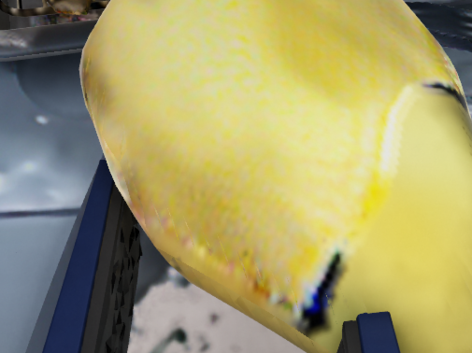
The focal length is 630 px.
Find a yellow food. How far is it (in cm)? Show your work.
Pixel: (352, 104)
Opposite edges: (136, 218), (471, 119)
Size in the image = √((471 - 136)² + (218 - 119)²) = 349 px
True size ≈ 6.3 cm
Depth = focal length · true size / size in the image = 630 · 6.3 / 349 = 11.4 cm
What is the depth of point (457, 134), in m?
0.113
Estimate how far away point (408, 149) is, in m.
0.107
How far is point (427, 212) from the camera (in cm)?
10.3
